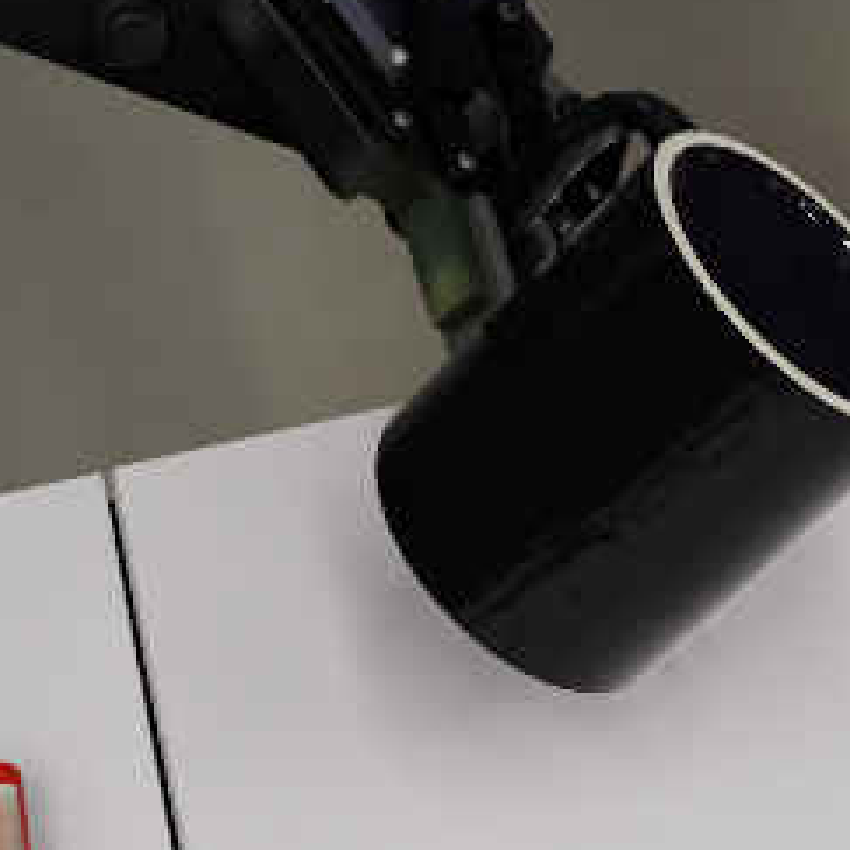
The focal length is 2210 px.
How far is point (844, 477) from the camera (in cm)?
45.5
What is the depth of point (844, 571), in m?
0.57
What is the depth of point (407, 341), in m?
1.54
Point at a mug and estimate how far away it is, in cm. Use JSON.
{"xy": [550, 533], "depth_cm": 45.5}
